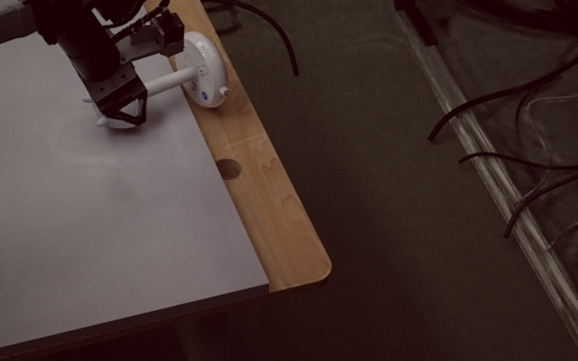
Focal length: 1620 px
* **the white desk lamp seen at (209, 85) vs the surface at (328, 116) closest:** The white desk lamp seen at (209, 85).
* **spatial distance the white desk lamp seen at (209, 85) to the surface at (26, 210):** 0.34 m.
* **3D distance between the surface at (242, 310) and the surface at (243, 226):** 0.66 m.
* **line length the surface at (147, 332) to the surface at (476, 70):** 0.99 m.
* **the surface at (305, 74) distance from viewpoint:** 3.42 m.
